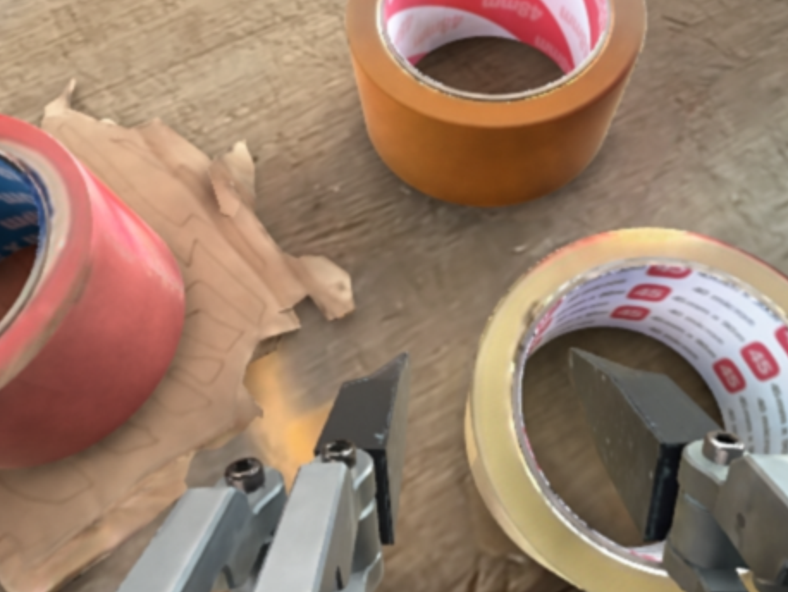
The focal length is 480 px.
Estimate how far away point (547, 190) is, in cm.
18.9
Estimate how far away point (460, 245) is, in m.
0.19
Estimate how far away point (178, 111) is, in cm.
21.1
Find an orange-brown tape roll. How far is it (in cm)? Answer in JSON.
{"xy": [601, 42], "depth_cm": 16.1}
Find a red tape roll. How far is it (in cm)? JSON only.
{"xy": [102, 260], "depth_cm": 13.3}
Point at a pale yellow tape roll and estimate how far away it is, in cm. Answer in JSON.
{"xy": [783, 333], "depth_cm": 12.7}
